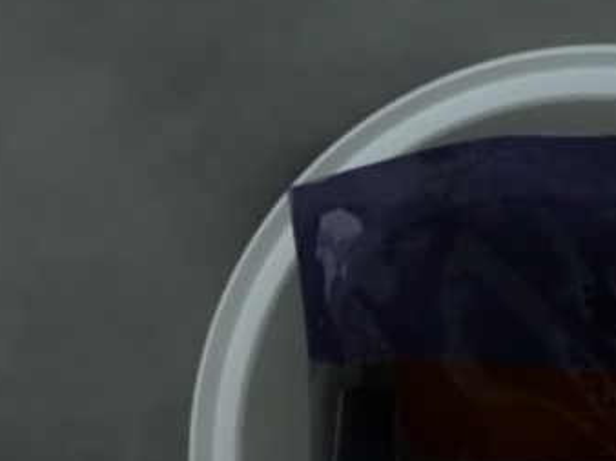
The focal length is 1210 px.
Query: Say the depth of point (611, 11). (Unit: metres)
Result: Approx. 0.183 metres
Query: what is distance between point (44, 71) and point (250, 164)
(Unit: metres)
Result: Approx. 0.036 metres
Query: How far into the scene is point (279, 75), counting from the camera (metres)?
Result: Approx. 0.189 metres
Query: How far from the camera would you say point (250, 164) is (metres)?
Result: Approx. 0.187 metres
